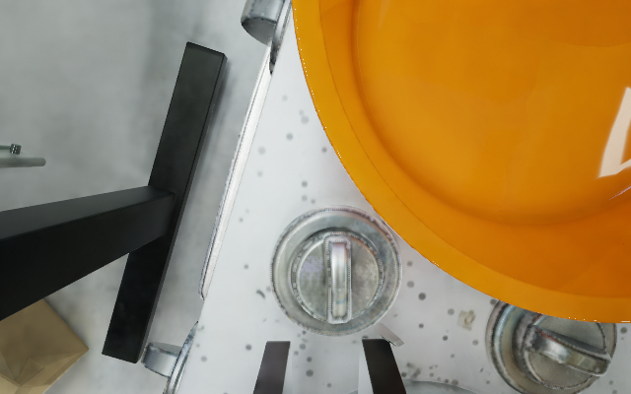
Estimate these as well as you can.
Give me the depth of the stove knob at x=337, y=259. Roughly is fine.
0.13 m

Work out which of the surface at x=183, y=361 and the surface at x=525, y=298 is closer to the camera.
the surface at x=525, y=298

Estimate, in the real 3D scene, the distance from the surface at x=78, y=327 to the stove knob at x=337, y=259. Roughly is fine.
0.81 m

What distance is the surface at x=351, y=21 from the camera at? Roughly is fine.
0.12 m

what's the gap in depth from the surface at x=599, y=182 to the surface at x=237, y=20
Roughly is fine.
0.55 m

I'd like the distance from the camera to the surface at x=94, y=58. Roughly is fine.
0.68 m

How long would a straight line from the surface at x=183, y=361 to the surface at x=525, y=298 be? Roughly is fine.
0.16 m

what depth is the surface at x=78, y=327 at
Roughly is fine.
0.73 m

